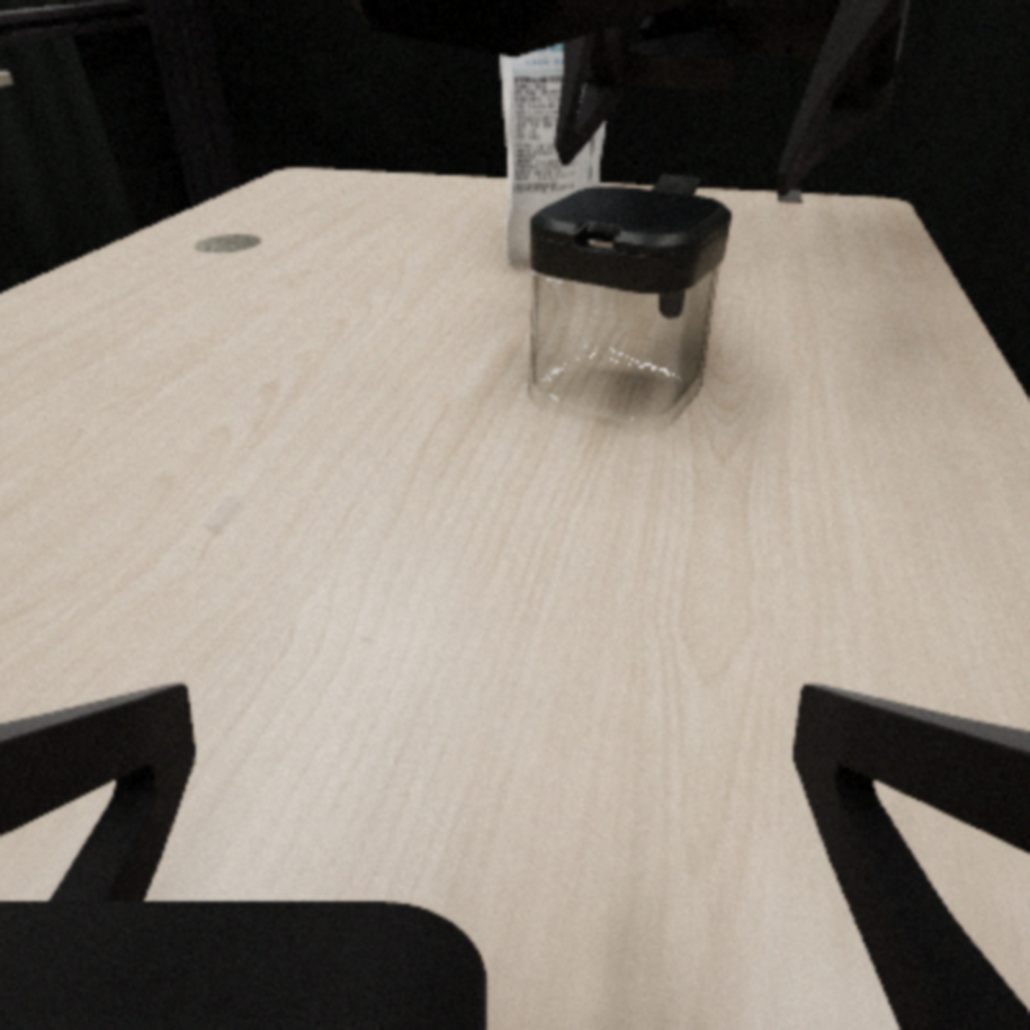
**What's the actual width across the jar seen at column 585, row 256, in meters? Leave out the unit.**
0.079

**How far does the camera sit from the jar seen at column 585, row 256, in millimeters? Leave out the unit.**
304

